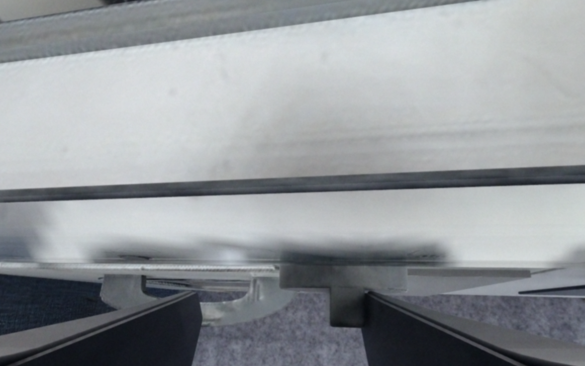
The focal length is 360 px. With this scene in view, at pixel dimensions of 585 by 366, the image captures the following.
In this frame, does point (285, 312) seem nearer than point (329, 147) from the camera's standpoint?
No

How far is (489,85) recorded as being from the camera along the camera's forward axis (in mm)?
62

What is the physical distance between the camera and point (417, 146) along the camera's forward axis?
61mm

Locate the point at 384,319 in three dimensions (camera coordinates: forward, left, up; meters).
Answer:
(0.078, -0.020, -0.030)

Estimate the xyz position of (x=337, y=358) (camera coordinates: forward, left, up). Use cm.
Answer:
(63.0, -8.0, -30.9)

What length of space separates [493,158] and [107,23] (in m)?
0.081

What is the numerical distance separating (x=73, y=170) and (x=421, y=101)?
2.72 inches

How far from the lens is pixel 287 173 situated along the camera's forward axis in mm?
64

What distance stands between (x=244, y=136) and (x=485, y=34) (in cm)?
4.7

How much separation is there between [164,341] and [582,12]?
0.323 ft

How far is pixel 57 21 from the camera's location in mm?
82

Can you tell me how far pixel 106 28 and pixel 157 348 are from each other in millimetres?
68

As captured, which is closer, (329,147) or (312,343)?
(329,147)

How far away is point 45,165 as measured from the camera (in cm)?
7.5

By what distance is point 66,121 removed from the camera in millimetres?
78

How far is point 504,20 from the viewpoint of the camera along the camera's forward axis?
6.5cm

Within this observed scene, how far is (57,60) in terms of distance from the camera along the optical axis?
0.085 m

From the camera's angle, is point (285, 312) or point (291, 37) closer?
point (291, 37)

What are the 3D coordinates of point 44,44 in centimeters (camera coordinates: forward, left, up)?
(8.3, 5.7, 3.2)

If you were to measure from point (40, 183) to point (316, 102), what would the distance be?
0.193 feet

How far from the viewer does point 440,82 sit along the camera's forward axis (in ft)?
0.209
